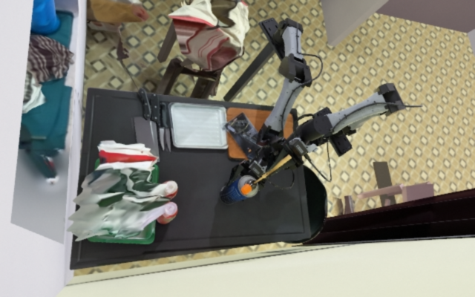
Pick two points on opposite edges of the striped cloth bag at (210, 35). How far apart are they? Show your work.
True span ≈ 30.8 cm
Opposite edges: (176, 35), (244, 35)
Apparent span = 244 - 176 = 68 px
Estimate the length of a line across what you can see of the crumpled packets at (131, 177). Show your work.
True span ≈ 27.3 cm
Opposite edges: (106, 235), (145, 147)
Apparent span = √((145 - 106)² + (235 - 147)²) = 96 px
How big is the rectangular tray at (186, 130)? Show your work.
True span ≈ 19.9 cm
Opposite edges: (170, 125), (223, 125)
Apparent span = 223 - 170 = 53 px
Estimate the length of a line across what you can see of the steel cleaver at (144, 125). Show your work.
True span ≈ 6.9 cm
Opposite edges: (135, 126), (155, 124)
Apparent span = √((155 - 135)² + (126 - 124)²) = 20 px
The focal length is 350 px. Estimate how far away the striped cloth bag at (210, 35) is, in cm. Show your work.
Depth = focal length · true span / apparent span = 350 · 30.8 / 68 = 158.5 cm
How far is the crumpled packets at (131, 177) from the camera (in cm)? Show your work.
Depth = focal length · true span / apparent span = 350 · 27.3 / 96 = 99.5 cm
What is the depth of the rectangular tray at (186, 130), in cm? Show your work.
Depth = focal length · true span / apparent span = 350 · 19.9 / 53 = 131.4 cm
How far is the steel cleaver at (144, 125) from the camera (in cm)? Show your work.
Depth = focal length · true span / apparent span = 350 · 6.9 / 20 = 120.8 cm
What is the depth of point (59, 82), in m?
1.088
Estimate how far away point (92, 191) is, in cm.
98.5
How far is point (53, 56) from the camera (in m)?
1.090
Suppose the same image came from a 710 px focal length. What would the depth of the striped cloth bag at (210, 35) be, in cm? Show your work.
Depth = focal length · true span / apparent span = 710 · 30.8 / 68 = 321.6 cm
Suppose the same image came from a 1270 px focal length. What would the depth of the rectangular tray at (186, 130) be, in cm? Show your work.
Depth = focal length · true span / apparent span = 1270 · 19.9 / 53 = 476.8 cm
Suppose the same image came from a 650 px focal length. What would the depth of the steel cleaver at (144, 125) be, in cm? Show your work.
Depth = focal length · true span / apparent span = 650 · 6.9 / 20 = 224.2 cm
